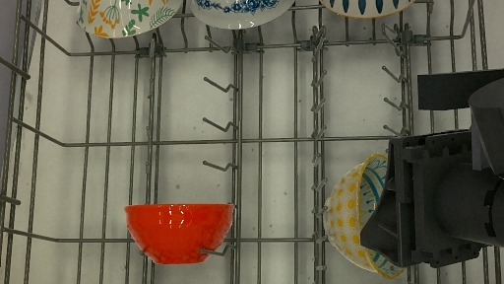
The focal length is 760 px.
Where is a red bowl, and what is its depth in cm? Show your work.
Location: (173, 224)
Edges: (129, 233), (227, 233)
Apparent span = 227 - 129 = 98 px
Real span ~ 9.6 cm
Distance = focal length * real span / apparent span = 760 * 9.6 / 98 = 74.4 cm
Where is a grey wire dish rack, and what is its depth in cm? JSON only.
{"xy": [237, 49], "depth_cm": 84.3}
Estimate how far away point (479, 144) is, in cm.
54.2
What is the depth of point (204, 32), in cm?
90.8
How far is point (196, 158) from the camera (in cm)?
87.5
